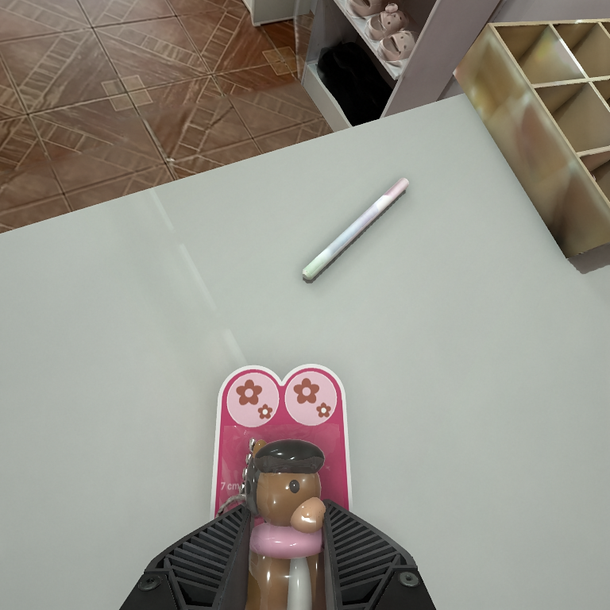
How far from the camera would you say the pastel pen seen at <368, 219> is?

It's 251 mm away.

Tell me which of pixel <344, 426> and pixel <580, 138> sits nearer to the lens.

Pixel <344, 426>, it seems.

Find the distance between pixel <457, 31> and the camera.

Its depth is about 1063 mm.

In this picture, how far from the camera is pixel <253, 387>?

Around 163 mm.

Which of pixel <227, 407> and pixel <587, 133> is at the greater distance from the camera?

My answer is pixel <587, 133>.

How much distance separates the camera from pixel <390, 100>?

Approximately 1221 mm.

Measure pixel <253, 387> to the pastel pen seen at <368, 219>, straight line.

Around 155 mm.

